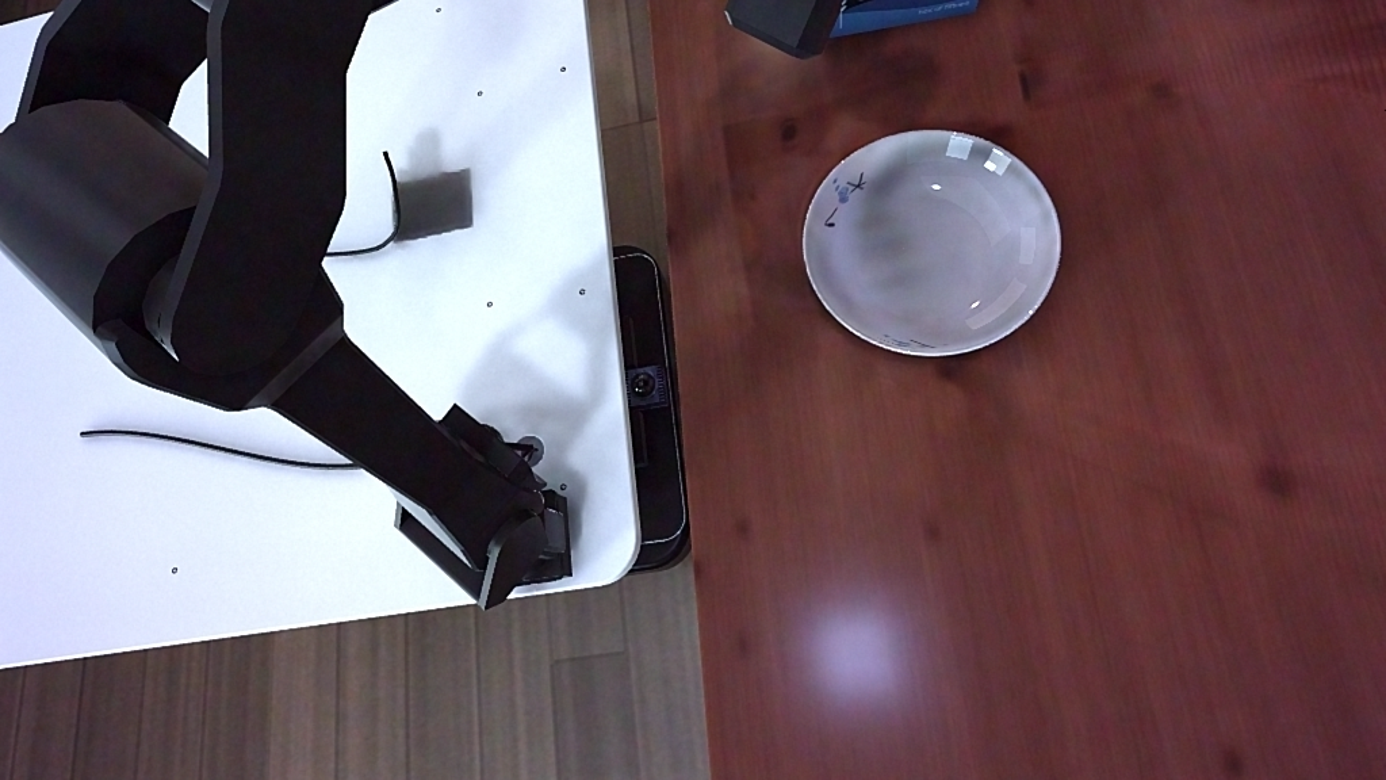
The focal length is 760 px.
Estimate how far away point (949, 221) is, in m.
0.58
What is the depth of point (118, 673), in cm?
142.2
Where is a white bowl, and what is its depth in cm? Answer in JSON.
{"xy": [922, 264], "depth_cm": 57.5}
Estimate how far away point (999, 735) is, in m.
0.49
